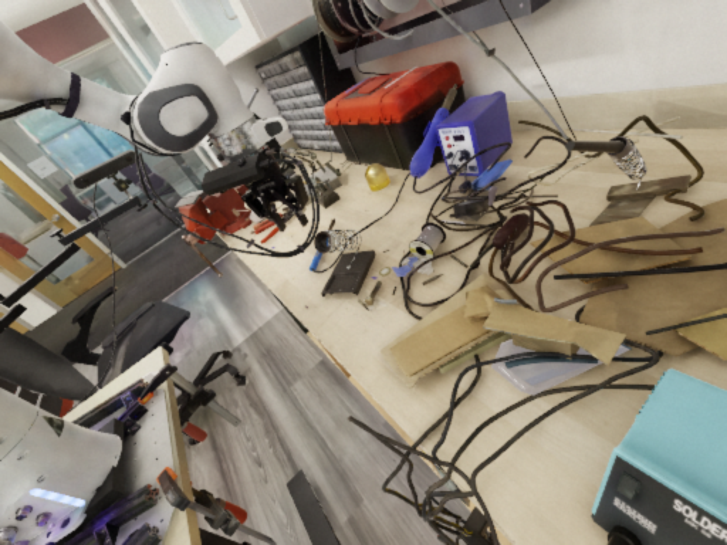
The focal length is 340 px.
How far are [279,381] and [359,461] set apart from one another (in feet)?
2.345

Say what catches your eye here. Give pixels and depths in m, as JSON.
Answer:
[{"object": "blue angular block", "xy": [483, 182], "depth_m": 0.738}, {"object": "small bag", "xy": [521, 371], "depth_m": 0.420}, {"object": "soldering iron holder", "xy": [357, 267], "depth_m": 0.715}, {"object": "iron stand", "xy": [632, 197], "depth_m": 0.561}]

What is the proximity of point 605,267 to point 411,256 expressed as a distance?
0.332 metres

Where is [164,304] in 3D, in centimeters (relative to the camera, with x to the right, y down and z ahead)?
(-120.1, 19.2, 202.2)

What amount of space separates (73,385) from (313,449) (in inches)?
43.26

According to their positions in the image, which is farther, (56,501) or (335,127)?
(335,127)

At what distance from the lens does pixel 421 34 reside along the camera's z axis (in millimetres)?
771

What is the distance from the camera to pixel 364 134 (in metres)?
1.054

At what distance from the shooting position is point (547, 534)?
30.9 cm

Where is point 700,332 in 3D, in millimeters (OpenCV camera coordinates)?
(361, 65, 360)

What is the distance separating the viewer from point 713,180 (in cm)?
52.4

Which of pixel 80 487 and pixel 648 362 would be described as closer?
pixel 648 362

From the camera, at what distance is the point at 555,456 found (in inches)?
13.74

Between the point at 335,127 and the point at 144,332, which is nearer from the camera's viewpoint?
the point at 335,127

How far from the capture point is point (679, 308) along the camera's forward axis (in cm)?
39.6

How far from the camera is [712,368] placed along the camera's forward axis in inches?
13.78

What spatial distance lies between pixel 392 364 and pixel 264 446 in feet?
4.690

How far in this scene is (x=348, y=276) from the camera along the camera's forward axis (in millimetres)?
714
